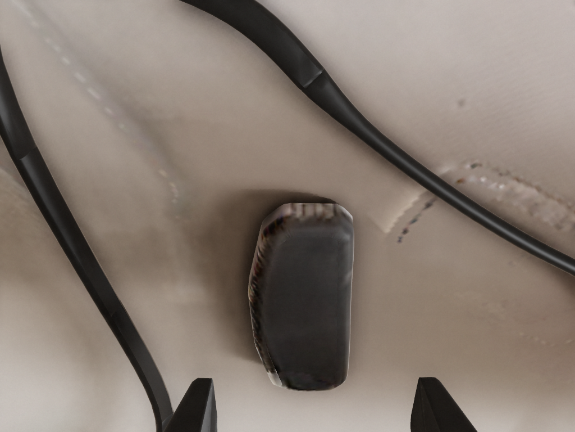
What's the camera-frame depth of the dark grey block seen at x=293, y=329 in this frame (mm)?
127 millimeters
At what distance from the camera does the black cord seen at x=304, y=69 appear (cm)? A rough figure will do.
9 centimeters
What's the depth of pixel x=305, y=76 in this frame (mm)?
87 millimeters
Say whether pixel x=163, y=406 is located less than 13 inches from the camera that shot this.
Yes
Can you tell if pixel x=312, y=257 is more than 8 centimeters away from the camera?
Yes
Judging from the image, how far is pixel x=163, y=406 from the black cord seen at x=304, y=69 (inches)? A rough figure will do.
3 inches
